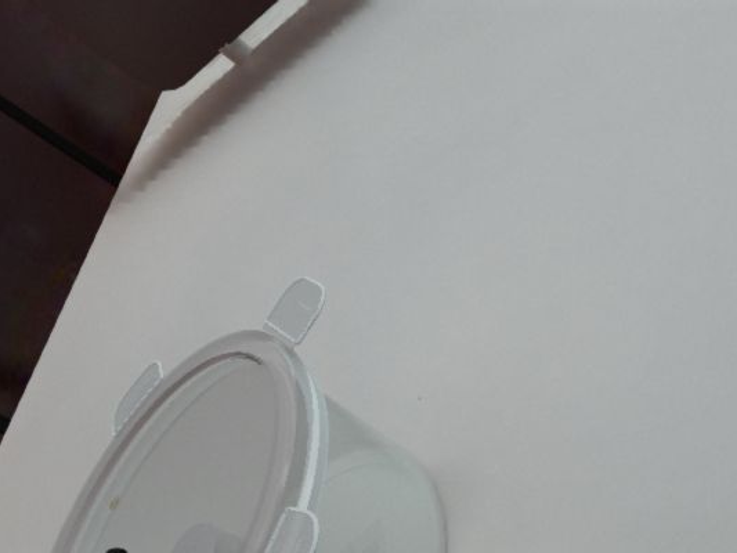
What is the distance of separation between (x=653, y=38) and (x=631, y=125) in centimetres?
5.0

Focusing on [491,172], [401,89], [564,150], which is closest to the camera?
[564,150]

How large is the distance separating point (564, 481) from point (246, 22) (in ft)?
2.233

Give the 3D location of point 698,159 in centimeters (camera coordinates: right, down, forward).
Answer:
(12.3, -4.4, 37.6)

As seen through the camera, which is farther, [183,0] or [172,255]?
[183,0]

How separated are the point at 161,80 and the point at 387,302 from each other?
58.5 cm

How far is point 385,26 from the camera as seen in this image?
714 millimetres

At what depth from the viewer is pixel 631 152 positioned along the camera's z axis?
0.411m

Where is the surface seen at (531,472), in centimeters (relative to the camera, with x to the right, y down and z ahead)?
(5.7, 6.9, 35.4)

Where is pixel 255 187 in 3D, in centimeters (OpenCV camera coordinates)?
(-8.3, -6.5, 74.1)

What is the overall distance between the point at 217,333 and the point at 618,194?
0.318 m

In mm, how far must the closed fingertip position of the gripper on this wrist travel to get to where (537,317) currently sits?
302

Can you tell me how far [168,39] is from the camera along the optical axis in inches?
37.65

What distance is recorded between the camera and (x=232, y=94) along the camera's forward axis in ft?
3.038

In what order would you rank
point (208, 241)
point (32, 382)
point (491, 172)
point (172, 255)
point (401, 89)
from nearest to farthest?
point (491, 172) → point (401, 89) → point (208, 241) → point (172, 255) → point (32, 382)

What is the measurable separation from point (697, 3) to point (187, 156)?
58.5cm

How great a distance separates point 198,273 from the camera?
734mm

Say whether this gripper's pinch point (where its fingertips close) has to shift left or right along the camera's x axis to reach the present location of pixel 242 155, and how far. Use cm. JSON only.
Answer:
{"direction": "left", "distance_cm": 9.4}

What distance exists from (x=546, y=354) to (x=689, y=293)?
62mm

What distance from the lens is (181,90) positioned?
3.592 ft

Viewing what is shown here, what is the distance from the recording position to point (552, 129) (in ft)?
1.534

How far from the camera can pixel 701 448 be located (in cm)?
30.3

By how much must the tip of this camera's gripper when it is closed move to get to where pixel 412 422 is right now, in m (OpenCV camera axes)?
(0.025, 0.023, 0.319)

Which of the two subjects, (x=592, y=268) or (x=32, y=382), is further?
(x=32, y=382)

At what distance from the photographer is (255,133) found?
0.811 m

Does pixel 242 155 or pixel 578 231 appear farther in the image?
pixel 242 155

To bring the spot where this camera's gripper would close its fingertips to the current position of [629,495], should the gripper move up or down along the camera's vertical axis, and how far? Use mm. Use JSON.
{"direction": "down", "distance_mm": 30}
